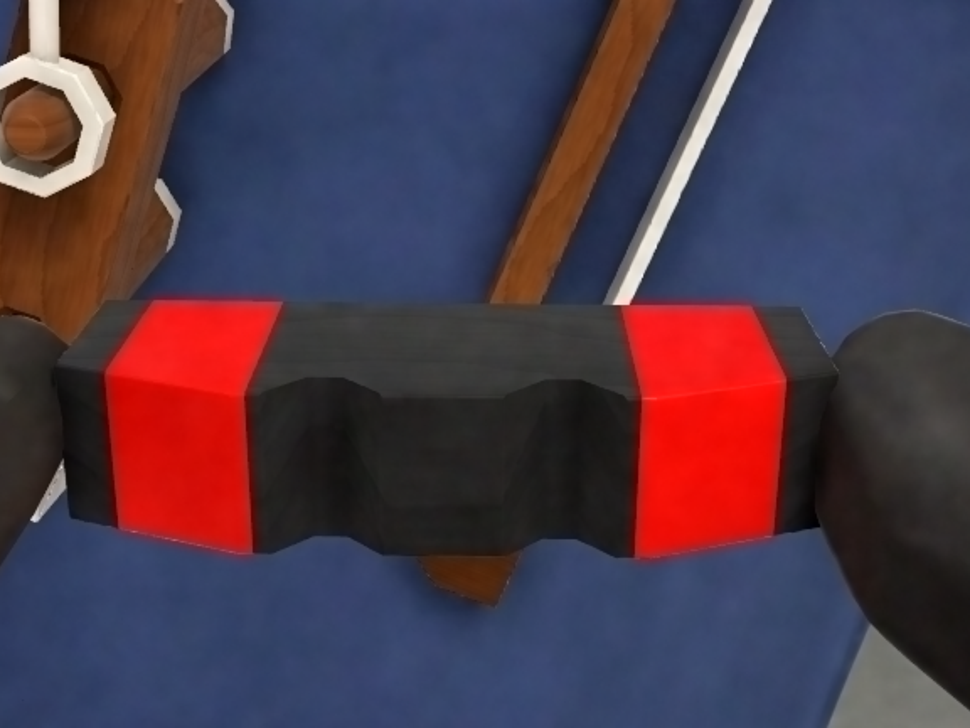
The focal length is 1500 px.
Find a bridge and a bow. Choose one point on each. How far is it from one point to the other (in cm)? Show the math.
Bridge: pixel (282, 396), depth ~ 9.9 cm
Bow: pixel (541, 216), depth ~ 26.8 cm
Difference in the image plane ~ 3.7 cm
Depth difference = 26.8 - 9.9 = 16.9 cm
Distance = sqrt(difference in the image plane**2 + depth difference**2) = sqrt(3.7**2 + 16.9**2) = 17.3 cm
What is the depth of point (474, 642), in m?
0.31
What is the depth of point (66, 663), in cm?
31.6
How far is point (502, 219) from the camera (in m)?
0.28
